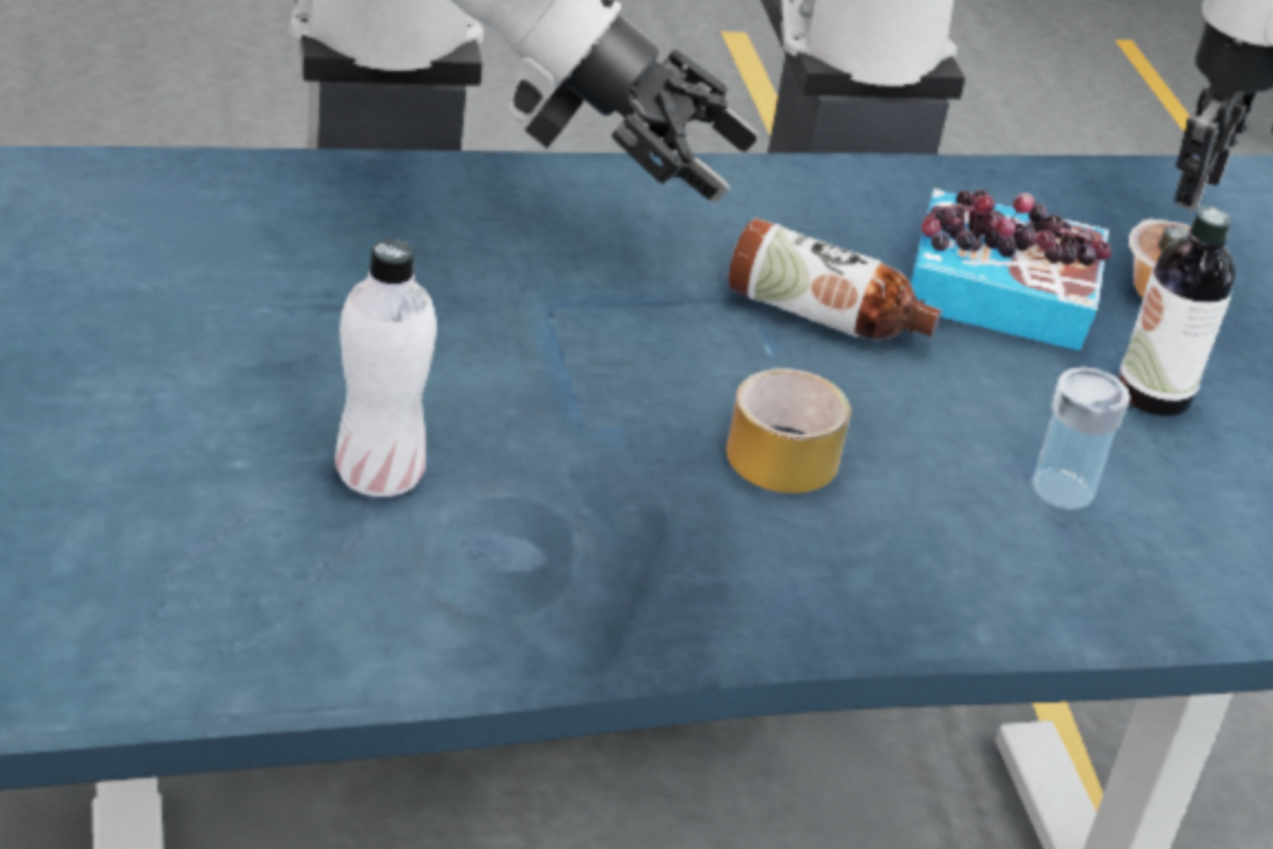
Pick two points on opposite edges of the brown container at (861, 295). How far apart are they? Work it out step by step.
Actual size ≈ 18.5 cm
Opposite edges: (734, 251), (938, 323)
Size in pixels = √((938 − 734)² + (323 − 251)²) = 216 px
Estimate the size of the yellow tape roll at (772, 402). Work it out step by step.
Actual size ≈ 8.9 cm
Opposite edges: (732, 419), (844, 442)
Size in pixels = √((844 − 732)² + (442 − 419)²) = 114 px
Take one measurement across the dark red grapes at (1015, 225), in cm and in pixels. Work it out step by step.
Actual size ≈ 15.2 cm
Opposite edges: (927, 216), (1090, 233)
Size in pixels = √((1090 − 927)² + (233 − 216)²) = 164 px
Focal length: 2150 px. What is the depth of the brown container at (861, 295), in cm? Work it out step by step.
Depth = focal length × actual size / size in pixels = 2150 × 18.5 / 216 = 184.1 cm
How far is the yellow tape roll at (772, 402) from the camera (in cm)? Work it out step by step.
Depth = focal length × actual size / size in pixels = 2150 × 8.9 / 114 = 167.9 cm
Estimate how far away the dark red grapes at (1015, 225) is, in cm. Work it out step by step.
Depth = focal length × actual size / size in pixels = 2150 × 15.2 / 164 = 199.3 cm
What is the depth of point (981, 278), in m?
1.871
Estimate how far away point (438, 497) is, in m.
1.606
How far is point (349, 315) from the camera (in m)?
1.508
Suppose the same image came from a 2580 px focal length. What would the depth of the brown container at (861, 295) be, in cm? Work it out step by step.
Depth = focal length × actual size / size in pixels = 2580 × 18.5 / 216 = 221.0 cm
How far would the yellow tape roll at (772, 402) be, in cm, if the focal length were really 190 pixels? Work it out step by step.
Depth = focal length × actual size / size in pixels = 190 × 8.9 / 114 = 14.8 cm
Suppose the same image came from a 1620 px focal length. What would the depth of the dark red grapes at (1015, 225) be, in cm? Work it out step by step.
Depth = focal length × actual size / size in pixels = 1620 × 15.2 / 164 = 150.1 cm
